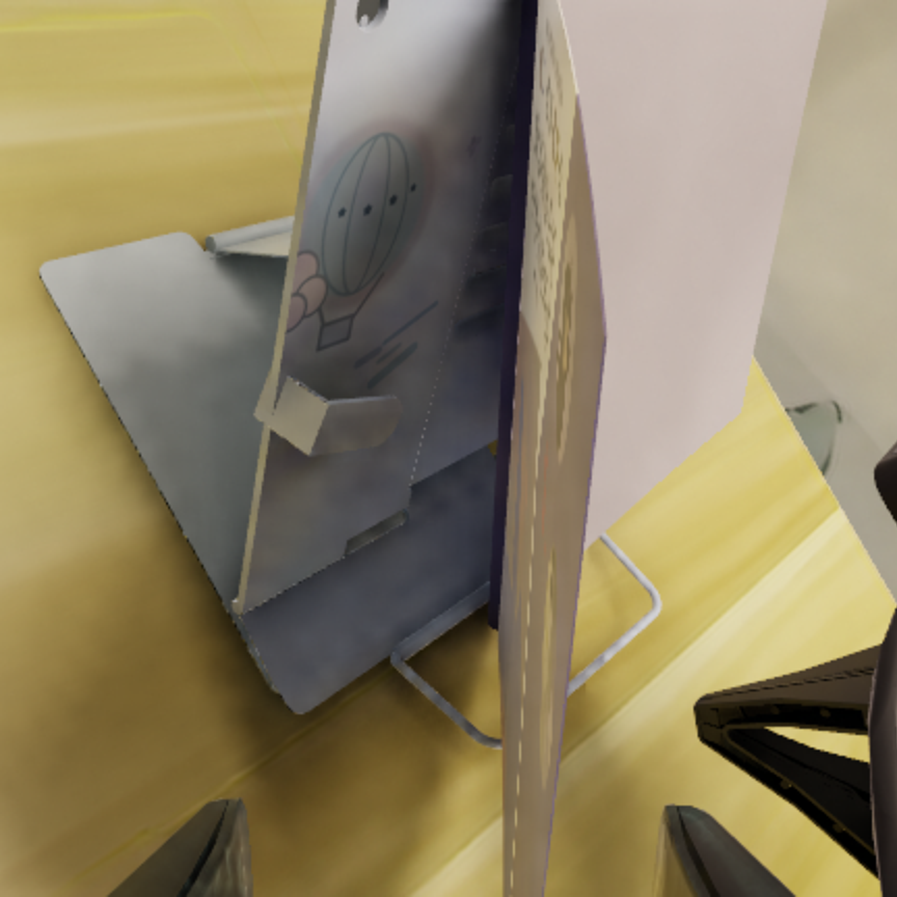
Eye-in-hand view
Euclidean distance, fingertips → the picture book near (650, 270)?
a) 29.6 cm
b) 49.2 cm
a
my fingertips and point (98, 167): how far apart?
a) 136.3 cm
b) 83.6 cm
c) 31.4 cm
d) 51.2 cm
c
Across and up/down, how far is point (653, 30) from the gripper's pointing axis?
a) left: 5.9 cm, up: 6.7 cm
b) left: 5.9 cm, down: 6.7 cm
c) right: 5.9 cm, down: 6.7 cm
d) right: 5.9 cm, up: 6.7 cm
d
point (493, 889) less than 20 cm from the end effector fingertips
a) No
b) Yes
a
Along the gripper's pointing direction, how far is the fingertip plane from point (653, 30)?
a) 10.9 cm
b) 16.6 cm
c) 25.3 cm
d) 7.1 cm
c
